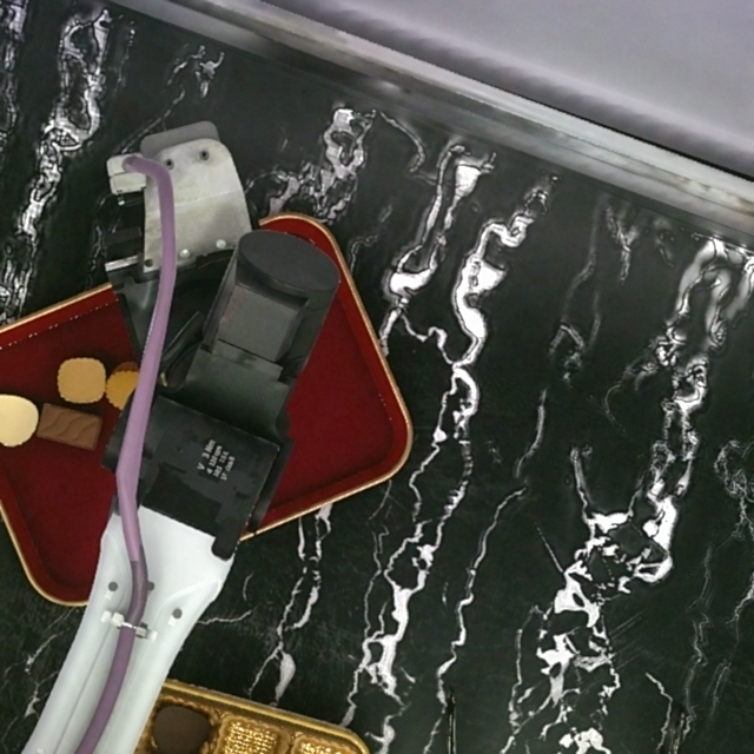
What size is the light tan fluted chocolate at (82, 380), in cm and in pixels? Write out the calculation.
Real span ≈ 2.7 cm
Endpoints: (58, 380), (104, 380)
Span in pixels = 104 - 58 = 46 px
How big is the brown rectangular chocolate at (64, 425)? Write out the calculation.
Real span ≈ 3.5 cm
Endpoints: (40, 419), (98, 434)
Span in pixels = sqrt((98 - 40)^2 + (434 - 419)^2) = 60 px
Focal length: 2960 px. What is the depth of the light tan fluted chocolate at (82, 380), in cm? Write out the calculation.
Distance from the camera = focal length * real span / span in pixels = 2960 * 2.7 / 46 = 173.7 cm
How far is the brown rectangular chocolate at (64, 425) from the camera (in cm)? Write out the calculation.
Distance from the camera = focal length * real span / span in pixels = 2960 * 3.5 / 60 = 172.7 cm
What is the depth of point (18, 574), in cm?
173.3
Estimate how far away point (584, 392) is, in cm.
175.7
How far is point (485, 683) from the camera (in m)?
1.743
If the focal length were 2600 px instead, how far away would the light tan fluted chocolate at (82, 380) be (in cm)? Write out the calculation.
Distance from the camera = focal length * real span / span in pixels = 2600 * 2.7 / 46 = 152.6 cm
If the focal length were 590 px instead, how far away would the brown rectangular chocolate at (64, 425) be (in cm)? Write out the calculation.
Distance from the camera = focal length * real span / span in pixels = 590 * 3.5 / 60 = 34.4 cm
